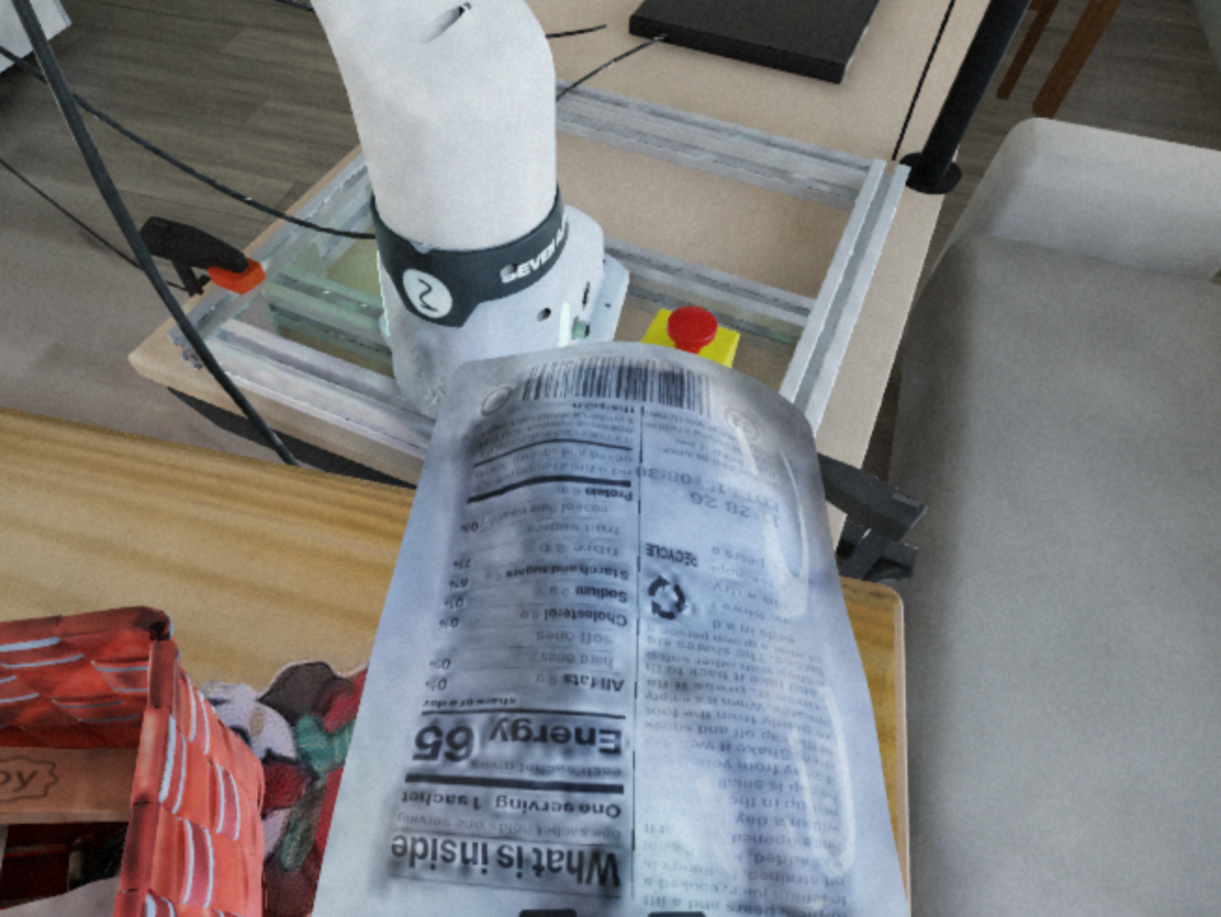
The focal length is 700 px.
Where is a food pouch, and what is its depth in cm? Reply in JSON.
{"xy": [697, 757], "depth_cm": 9.7}
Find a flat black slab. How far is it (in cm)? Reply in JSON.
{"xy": [715, 0], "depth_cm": 91.4}
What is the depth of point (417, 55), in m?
0.332
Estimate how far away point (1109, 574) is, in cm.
90.6
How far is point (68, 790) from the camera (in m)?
0.164
